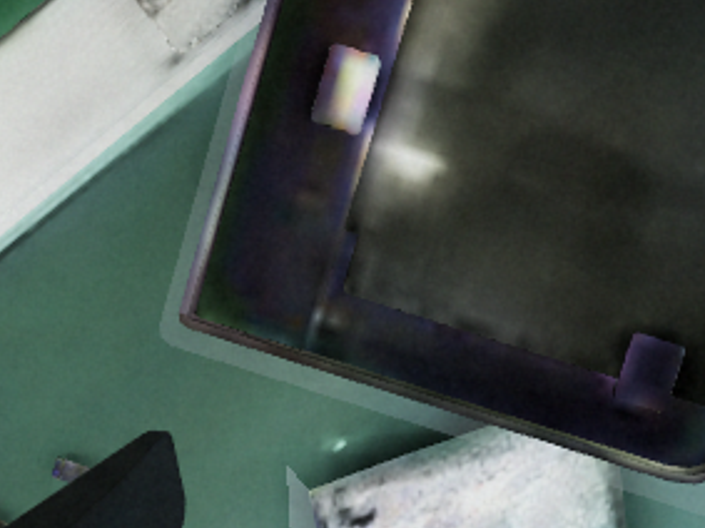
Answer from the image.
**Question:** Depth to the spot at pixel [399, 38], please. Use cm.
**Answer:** 13.8 cm

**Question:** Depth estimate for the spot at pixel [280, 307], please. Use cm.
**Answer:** 14.1 cm

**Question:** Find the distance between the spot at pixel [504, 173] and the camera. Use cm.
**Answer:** 13.6 cm

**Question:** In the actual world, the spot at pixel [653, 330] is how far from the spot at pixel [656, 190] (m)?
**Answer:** 0.021 m

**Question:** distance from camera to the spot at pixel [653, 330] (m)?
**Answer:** 0.133 m

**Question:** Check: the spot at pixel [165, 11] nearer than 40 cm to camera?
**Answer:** yes

